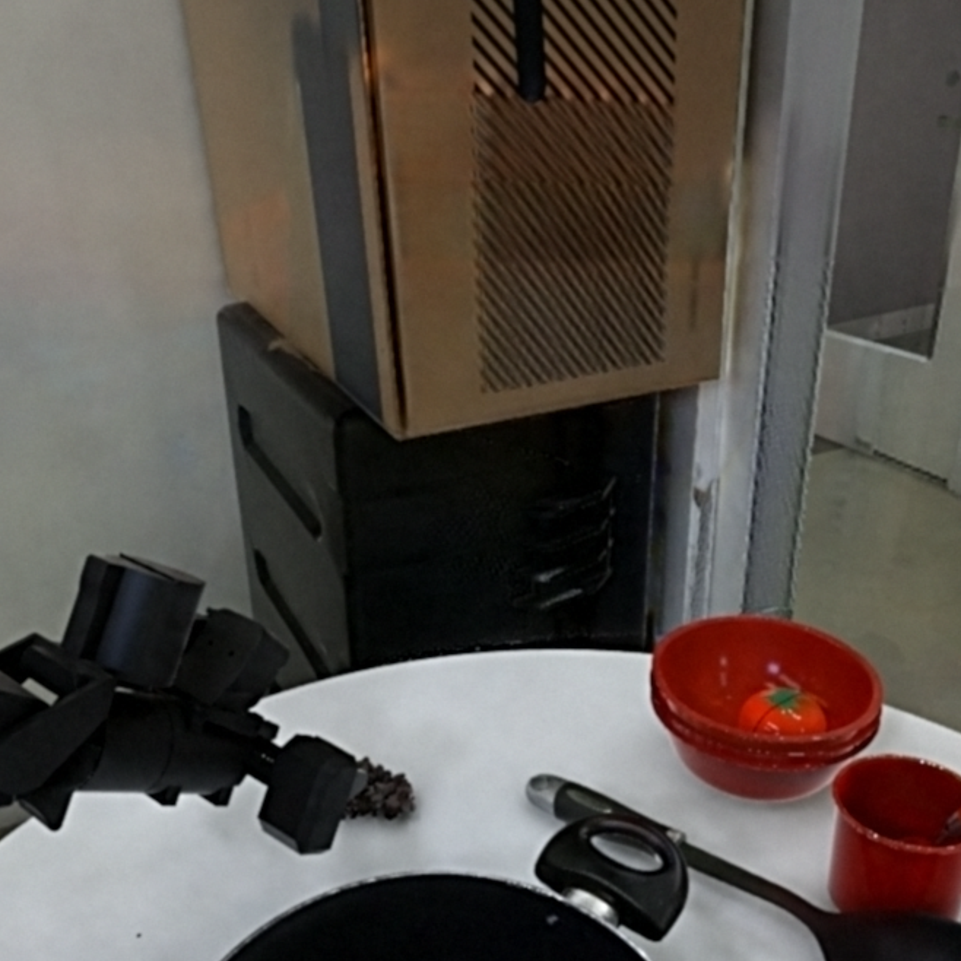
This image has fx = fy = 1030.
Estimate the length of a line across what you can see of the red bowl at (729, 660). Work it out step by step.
Actual size: about 15.9 cm
Edge pixels: (651, 660), (880, 706)
Apparent size = sqrt((880 - 651)^2 + (706 - 660)^2) = 234 px
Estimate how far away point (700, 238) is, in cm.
92.4
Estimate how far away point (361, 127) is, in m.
0.790
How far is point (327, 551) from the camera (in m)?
1.081
